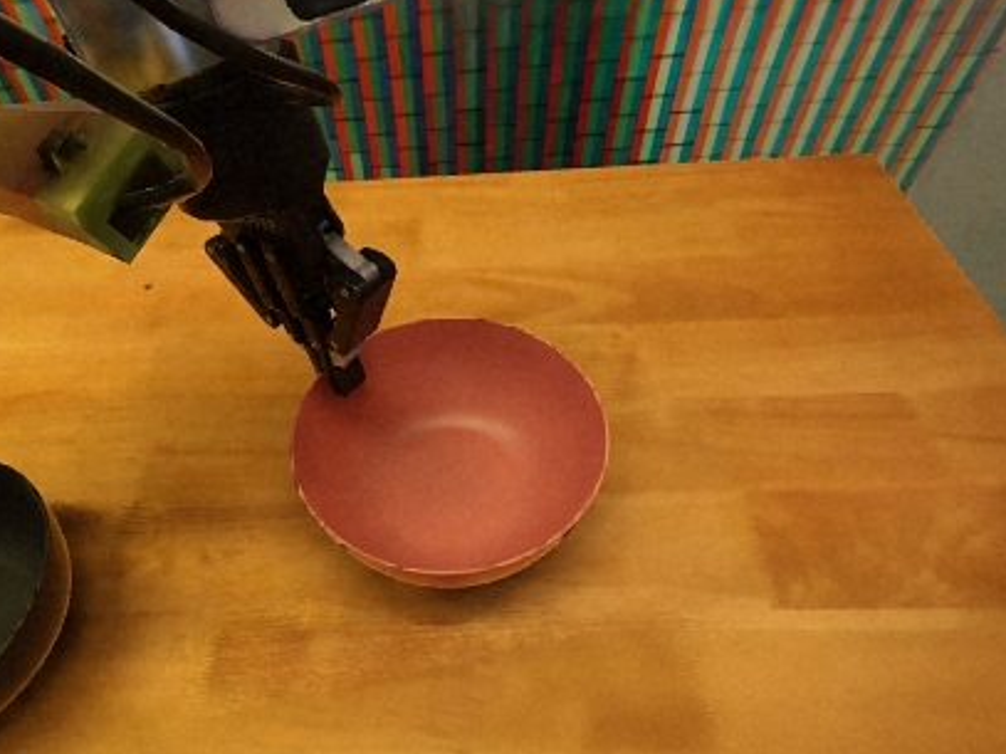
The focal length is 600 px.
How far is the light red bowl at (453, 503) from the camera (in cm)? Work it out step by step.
Physical size: about 16.8 cm
Opposite edges: (346, 550), (550, 346)
Apparent size = sqrt((550 - 346)^2 + (550 - 346)^2) = 288 px
Distance = focal length * physical size / apparent size = 600 * 16.8 / 288 = 35.0 cm
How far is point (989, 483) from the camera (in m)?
0.370
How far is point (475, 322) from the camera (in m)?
0.369
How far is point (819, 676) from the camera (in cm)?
31.3
